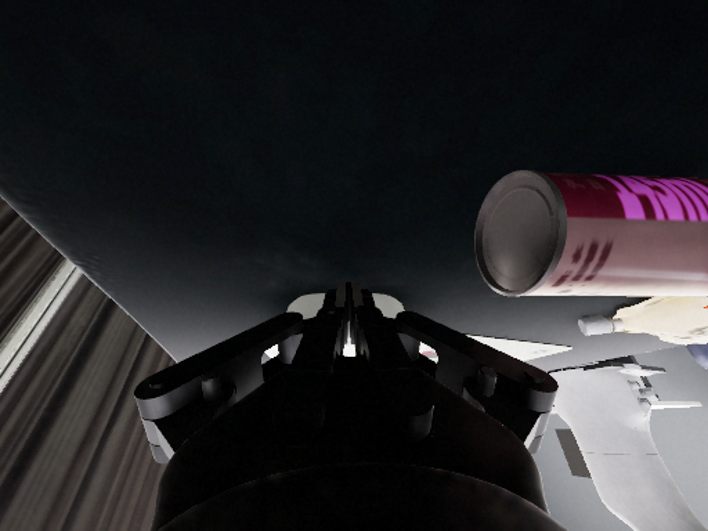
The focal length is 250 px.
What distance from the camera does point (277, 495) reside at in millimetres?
26

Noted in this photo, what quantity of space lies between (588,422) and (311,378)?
674mm

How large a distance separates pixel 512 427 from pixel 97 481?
980 millimetres

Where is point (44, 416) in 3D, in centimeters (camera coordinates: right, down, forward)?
(-70.6, 34.6, 57.2)

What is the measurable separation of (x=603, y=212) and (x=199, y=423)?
0.139 metres

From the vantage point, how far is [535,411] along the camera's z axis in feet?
0.242

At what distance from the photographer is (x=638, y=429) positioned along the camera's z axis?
17.63 inches

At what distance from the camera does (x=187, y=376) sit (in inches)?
2.97

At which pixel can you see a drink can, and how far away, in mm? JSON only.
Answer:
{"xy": [620, 223], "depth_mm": 82}

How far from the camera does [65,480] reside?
56.9 cm

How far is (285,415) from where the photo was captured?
54mm

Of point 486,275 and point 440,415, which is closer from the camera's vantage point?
point 440,415

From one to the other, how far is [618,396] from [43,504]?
3.910 feet

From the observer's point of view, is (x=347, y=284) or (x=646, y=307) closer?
(x=347, y=284)

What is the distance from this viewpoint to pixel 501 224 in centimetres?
11.4

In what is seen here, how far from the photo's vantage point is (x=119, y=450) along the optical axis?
655 millimetres

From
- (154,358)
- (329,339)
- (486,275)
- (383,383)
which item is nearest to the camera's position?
(383,383)

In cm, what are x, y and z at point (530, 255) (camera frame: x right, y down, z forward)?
(6.8, -0.4, 9.6)
